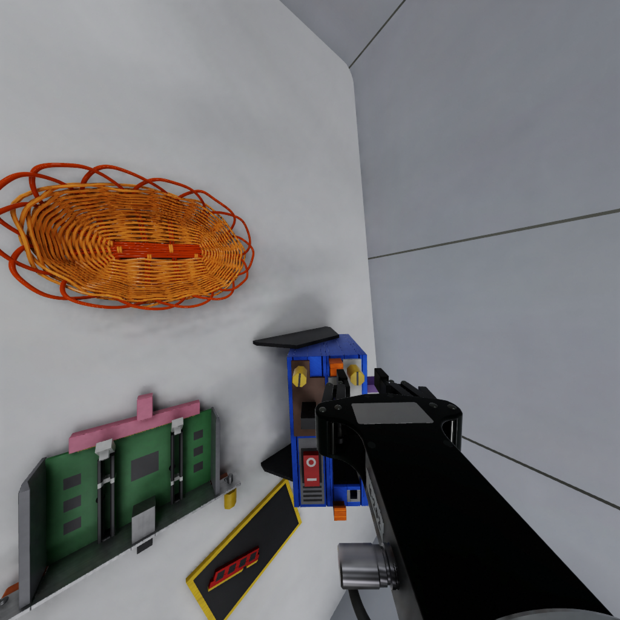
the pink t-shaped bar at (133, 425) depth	7.4 in
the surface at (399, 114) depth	13.9 in
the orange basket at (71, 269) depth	6.2 in
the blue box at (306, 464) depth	8.4 in
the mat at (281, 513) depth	12.4 in
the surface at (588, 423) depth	10.3 in
